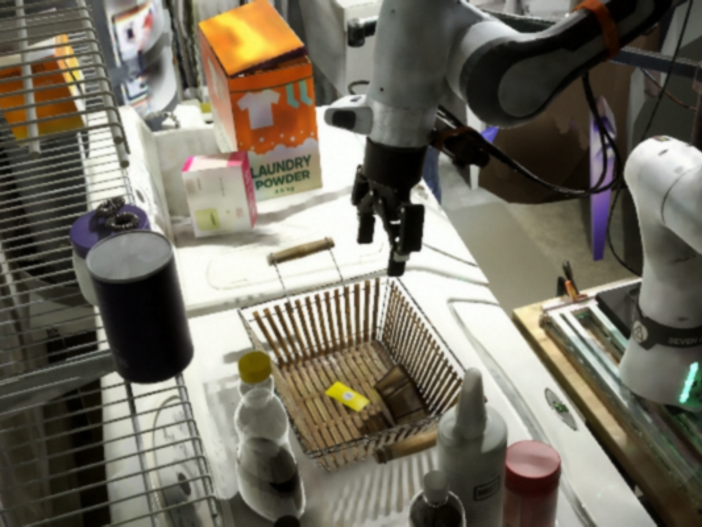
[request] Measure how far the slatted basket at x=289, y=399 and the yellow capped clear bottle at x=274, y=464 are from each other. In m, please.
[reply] 0.2 meters
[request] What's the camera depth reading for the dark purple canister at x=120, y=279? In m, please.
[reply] 0.9 meters
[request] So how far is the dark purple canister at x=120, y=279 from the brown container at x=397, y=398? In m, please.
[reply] 0.5 meters
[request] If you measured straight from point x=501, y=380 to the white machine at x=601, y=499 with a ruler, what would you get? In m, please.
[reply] 0.3 meters
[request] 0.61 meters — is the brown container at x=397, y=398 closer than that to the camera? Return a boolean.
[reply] false
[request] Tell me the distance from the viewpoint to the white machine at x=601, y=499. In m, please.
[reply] 1.2 meters
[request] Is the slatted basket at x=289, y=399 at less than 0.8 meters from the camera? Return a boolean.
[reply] false
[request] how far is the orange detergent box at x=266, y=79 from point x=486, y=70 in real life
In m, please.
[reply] 0.8 meters
